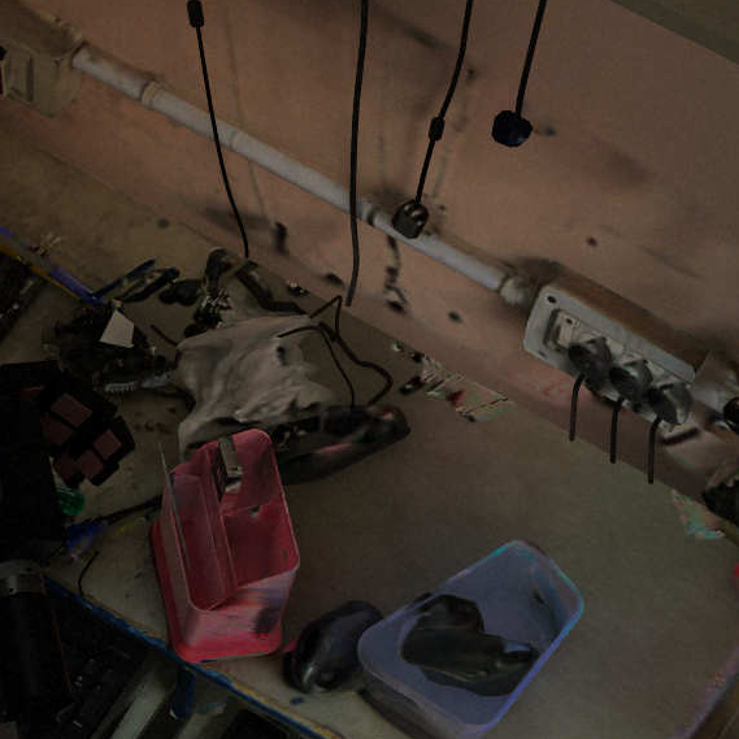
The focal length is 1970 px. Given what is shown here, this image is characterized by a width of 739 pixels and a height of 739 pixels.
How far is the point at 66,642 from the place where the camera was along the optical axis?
185.2 centimetres

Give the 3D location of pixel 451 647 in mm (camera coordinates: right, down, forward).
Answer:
(73, 248, 1756)

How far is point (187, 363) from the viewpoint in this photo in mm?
1922

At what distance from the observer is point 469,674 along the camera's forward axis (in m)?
1.756

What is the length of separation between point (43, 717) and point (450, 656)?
1.424 ft

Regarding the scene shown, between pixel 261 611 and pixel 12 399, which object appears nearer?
pixel 12 399

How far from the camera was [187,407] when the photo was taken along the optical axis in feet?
6.309

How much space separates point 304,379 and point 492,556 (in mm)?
260

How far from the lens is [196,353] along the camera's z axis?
1927 millimetres

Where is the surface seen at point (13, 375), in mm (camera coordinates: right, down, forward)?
(-287, 5, 1592)

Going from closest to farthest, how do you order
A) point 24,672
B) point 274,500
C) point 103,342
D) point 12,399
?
1. point 24,672
2. point 12,399
3. point 274,500
4. point 103,342

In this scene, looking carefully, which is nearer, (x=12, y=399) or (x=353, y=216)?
(x=12, y=399)

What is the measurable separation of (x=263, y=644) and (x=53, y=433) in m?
0.283

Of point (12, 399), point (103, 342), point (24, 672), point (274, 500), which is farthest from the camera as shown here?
point (103, 342)

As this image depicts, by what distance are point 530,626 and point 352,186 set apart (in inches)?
17.98

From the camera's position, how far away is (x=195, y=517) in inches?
72.25

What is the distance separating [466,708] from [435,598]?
4.15 inches

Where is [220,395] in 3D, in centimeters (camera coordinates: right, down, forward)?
(-14.5, 2.5, 191.7)

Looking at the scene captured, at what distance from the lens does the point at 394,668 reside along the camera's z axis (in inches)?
70.72

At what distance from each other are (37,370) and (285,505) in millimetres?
253

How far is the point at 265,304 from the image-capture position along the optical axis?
201.1 cm

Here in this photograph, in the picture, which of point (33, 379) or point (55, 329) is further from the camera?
point (55, 329)

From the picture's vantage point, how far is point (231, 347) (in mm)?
1946
